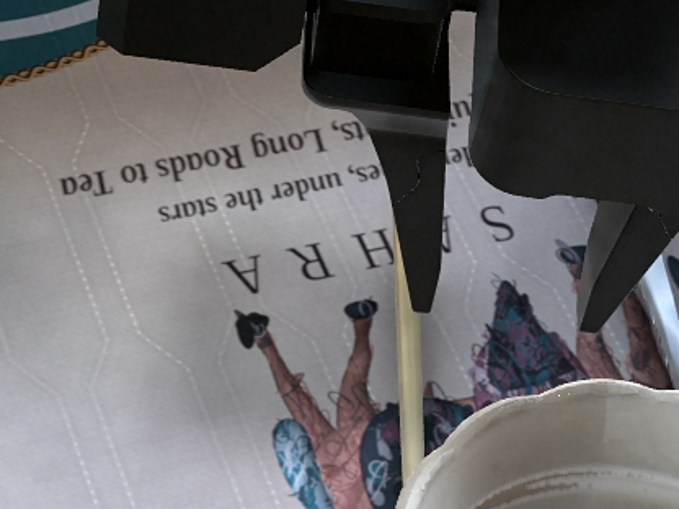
<question>camera to the spot at (216, 46) distance pls
A rough figure will do. Spell it out.</question>
<answer>twenty inches</answer>
<question>nearer the camera? the spot at (661, 217) or the spot at (614, 105)</question>
<answer>the spot at (614, 105)</answer>
<question>Tell me the distance from the camera to the spot at (483, 147). A rough figure will do. Spell it out.</question>
<answer>eighteen inches</answer>
<question>Compute the depth of the spot at (417, 211) in camera coordinates. A rough figure will do. Spell it out.</question>
<answer>twenty-two inches</answer>
<question>From where this photo was taken, how far away is the spot at (668, 400)? A rough figure will do. Spell it out.</question>
<answer>nineteen inches</answer>
<question>Could you estimate how far the spot at (607, 389) is from the camera? A rough figure will do. Spell it out.</question>
<answer>nineteen inches</answer>
